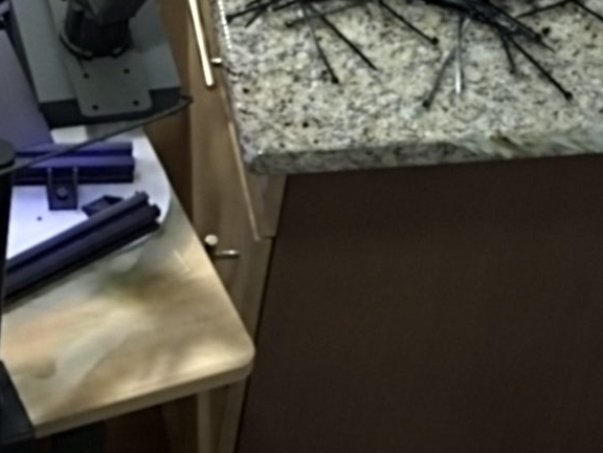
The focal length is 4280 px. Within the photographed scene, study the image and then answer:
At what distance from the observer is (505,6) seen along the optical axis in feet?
13.909

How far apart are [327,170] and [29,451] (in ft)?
1.403

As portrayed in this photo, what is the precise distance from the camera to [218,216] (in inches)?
173.59

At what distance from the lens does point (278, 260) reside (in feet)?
13.994

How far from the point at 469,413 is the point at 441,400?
0.046 m

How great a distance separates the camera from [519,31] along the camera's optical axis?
4221 mm

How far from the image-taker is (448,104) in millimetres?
4150

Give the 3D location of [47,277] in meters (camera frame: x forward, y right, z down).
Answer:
(4.008, -0.238, 0.048)

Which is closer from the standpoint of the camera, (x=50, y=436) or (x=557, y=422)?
(x=50, y=436)

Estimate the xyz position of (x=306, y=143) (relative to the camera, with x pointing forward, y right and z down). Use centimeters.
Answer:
(409.8, 0.5, -8.0)

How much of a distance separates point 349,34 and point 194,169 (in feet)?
1.276

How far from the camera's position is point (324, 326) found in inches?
171.95

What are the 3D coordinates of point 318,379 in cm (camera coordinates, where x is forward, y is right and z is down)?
(443.8, 1.8, 15.8)

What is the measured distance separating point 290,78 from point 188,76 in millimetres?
383

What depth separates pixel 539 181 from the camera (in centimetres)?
424.3

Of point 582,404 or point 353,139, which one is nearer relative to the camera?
point 353,139

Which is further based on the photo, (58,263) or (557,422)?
(557,422)

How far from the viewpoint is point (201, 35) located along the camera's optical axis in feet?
14.027

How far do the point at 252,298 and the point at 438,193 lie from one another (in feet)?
0.741

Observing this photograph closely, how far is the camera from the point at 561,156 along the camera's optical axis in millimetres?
4218
